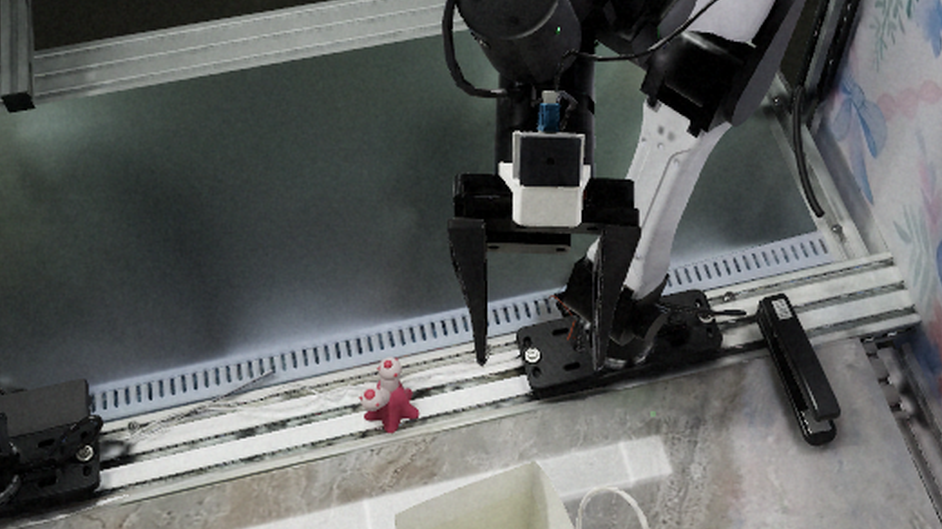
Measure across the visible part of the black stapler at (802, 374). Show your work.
Physical span ≈ 15.8 cm
Edge pixels: (770, 295), (830, 443)
Span in pixels = √((830 − 770)² + (443 − 295)²) = 160 px
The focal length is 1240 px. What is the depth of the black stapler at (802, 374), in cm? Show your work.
Distance from the camera = focal length × physical span / span in pixels = 1240 × 15.8 / 160 = 122.5 cm
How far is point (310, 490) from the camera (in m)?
1.172
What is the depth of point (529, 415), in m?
1.221
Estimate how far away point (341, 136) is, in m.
1.421
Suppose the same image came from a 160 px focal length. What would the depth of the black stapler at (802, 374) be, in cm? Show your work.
Distance from the camera = focal length × physical span / span in pixels = 160 × 15.8 / 160 = 15.8 cm
